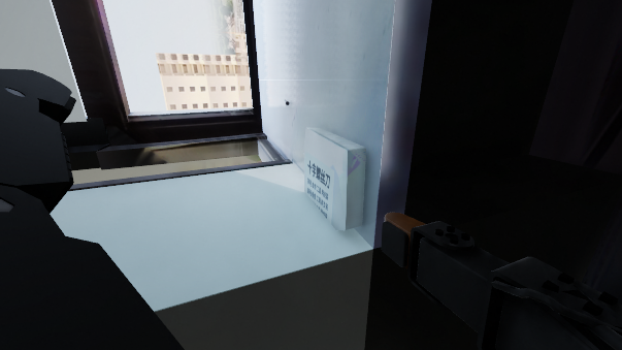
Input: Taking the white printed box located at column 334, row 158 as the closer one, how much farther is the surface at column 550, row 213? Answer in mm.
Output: 110 mm
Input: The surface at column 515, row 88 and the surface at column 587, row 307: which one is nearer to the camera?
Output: The surface at column 587, row 307
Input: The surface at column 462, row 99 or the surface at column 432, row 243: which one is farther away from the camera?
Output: The surface at column 462, row 99
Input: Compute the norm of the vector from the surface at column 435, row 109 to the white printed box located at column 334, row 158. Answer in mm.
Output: 278 mm
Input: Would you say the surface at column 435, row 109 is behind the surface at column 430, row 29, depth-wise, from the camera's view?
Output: Yes
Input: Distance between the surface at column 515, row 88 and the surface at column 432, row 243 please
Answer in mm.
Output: 550 mm
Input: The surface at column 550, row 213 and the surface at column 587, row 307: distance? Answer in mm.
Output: 416 mm
